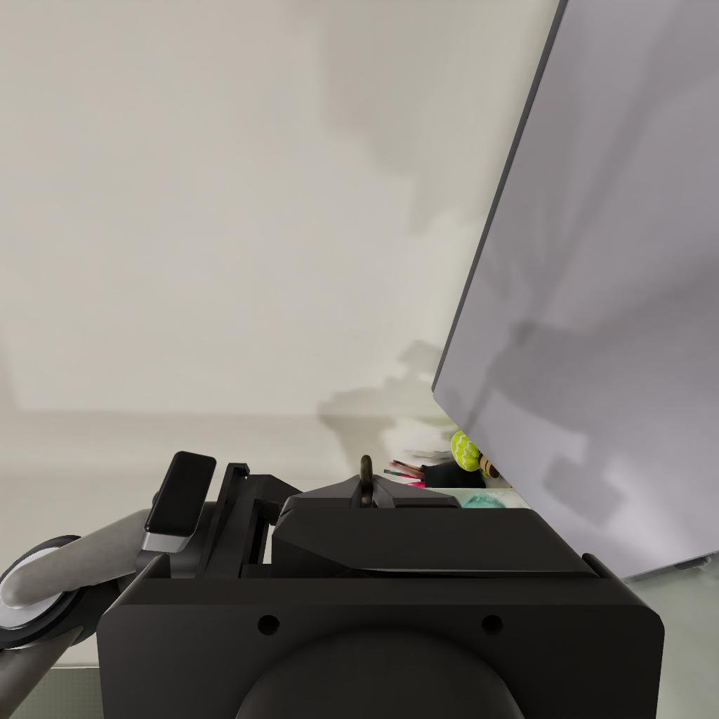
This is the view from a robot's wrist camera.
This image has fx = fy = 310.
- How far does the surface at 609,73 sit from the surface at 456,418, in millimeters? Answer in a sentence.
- Measured in 3D, the distance from the surface at 456,418 to the surface at 609,73 is 299 millimeters.
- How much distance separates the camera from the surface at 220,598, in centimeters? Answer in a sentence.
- From the viewpoint of this photo, the surface at 220,598 is 6 centimeters away.
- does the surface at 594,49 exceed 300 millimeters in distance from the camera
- nope
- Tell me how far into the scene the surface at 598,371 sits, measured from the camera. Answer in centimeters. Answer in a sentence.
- Looking through the camera, the surface at 598,371 is about 20 centimeters away.
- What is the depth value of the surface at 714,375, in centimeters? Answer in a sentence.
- Measured from the camera, the surface at 714,375 is 16 centimeters away.
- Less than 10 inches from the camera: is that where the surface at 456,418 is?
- nope
